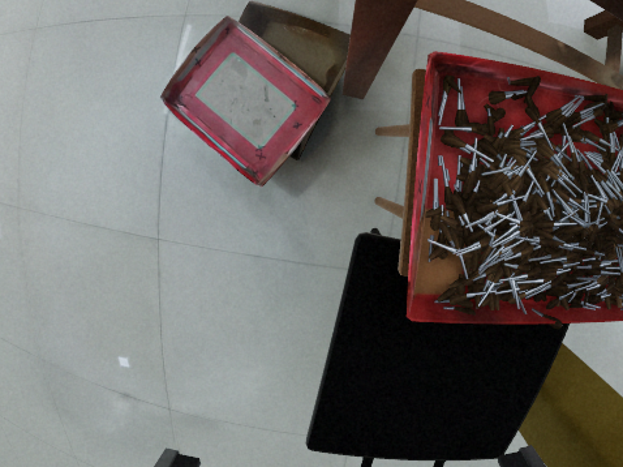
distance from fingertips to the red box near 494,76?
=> Approximately 319 millimeters
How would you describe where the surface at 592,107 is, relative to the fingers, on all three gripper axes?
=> Right 255 millimeters, up 148 millimeters, forward 221 millimeters
